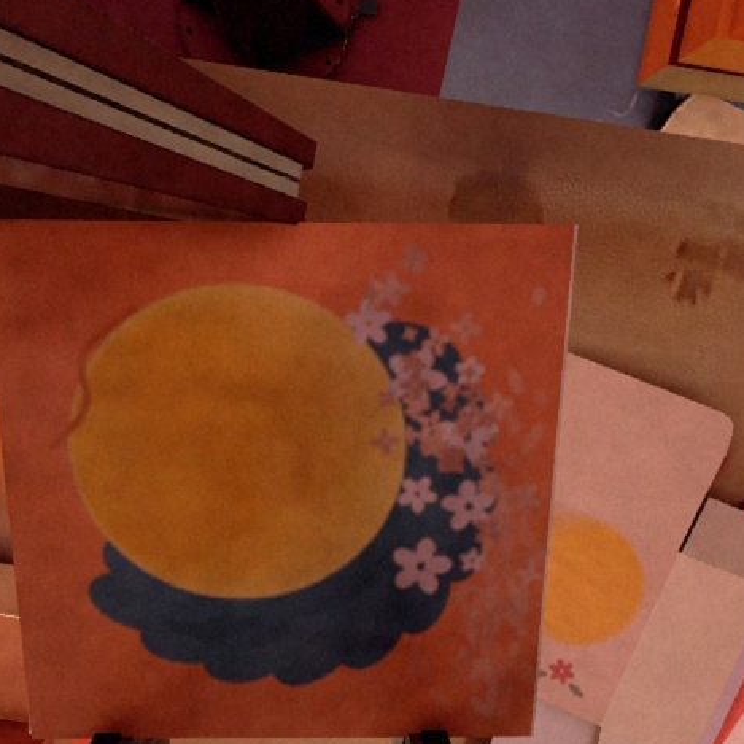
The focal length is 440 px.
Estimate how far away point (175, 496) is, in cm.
6.6
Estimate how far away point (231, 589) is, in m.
0.068
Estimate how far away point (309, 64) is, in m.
0.651
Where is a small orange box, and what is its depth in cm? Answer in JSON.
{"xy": [180, 574], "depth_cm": 6.8}
